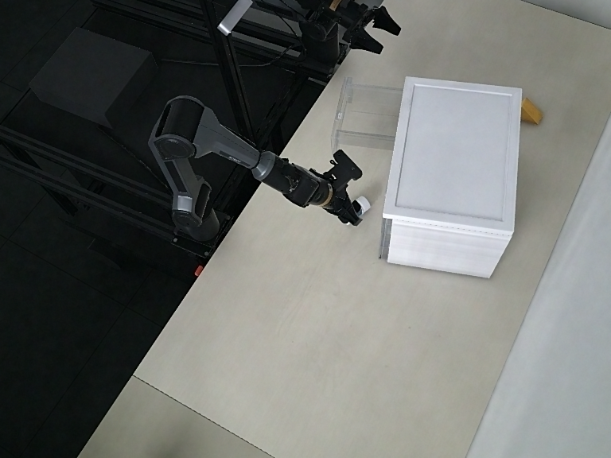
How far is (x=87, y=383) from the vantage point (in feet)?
6.717

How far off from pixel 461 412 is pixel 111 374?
52.14 inches

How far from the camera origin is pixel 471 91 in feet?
4.143

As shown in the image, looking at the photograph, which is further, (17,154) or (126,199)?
(126,199)

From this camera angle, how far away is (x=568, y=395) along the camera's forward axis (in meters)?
0.598

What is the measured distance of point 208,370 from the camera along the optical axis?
1.273 metres

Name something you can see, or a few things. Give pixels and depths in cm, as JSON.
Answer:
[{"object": "yellow wedge", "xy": [532, 116], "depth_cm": 147.7}, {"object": "white drawer cabinet", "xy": [461, 230], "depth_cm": 114.1}]

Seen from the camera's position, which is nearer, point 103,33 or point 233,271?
point 233,271

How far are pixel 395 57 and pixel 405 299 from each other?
704mm

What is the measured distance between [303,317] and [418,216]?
14.13 inches

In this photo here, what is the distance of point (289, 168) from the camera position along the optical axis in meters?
1.085

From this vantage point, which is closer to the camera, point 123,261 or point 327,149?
point 327,149

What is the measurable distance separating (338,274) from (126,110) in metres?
0.758

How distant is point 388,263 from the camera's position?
4.434 ft

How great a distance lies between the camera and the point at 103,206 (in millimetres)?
1459

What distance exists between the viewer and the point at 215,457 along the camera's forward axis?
119.3cm

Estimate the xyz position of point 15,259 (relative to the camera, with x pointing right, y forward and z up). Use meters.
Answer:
(-1.131, 2.289, -0.119)

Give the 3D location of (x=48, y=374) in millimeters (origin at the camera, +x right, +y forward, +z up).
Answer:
(-906, 2072, -516)
